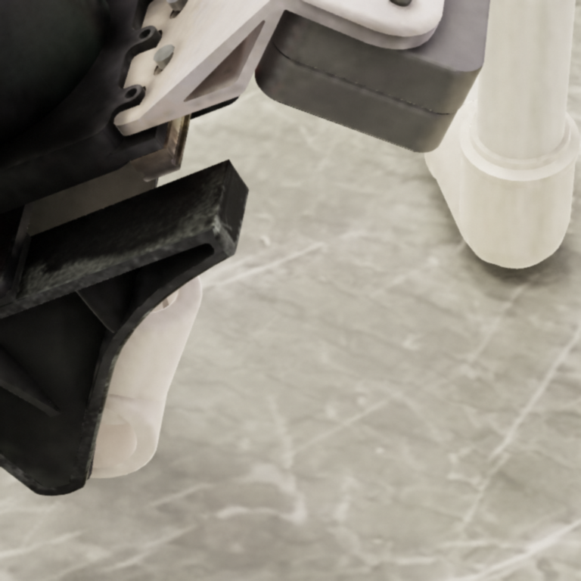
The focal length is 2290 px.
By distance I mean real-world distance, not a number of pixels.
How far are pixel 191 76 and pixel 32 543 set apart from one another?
217mm

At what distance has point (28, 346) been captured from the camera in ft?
1.72

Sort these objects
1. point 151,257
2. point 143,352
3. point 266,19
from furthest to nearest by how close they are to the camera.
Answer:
point 143,352, point 151,257, point 266,19

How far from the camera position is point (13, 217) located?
1.655 feet

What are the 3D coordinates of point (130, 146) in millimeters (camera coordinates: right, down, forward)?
(-33, -30, 473)

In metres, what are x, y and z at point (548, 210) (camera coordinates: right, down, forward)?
(0.075, -0.023, 0.662)

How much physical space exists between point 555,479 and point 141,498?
4.59 inches

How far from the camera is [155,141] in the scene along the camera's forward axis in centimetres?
47.2

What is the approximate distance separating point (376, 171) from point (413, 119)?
0.866ft

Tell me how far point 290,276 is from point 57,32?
224 mm

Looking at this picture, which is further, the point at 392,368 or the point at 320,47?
the point at 392,368

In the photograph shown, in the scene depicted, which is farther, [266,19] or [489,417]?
[489,417]

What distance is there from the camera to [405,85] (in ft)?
1.49

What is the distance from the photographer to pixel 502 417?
2.157 feet

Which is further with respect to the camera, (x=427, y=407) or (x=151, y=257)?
(x=427, y=407)

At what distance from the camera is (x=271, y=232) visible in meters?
0.71

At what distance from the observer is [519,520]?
63.4 cm

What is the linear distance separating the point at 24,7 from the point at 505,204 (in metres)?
0.22

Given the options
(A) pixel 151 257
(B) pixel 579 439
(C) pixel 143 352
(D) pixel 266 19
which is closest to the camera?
(D) pixel 266 19

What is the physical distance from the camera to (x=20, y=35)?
1.570ft

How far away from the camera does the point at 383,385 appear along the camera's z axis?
66.7 centimetres

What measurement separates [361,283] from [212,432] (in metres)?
0.07

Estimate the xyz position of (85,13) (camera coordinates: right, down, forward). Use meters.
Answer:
(-0.044, -0.060, 0.493)
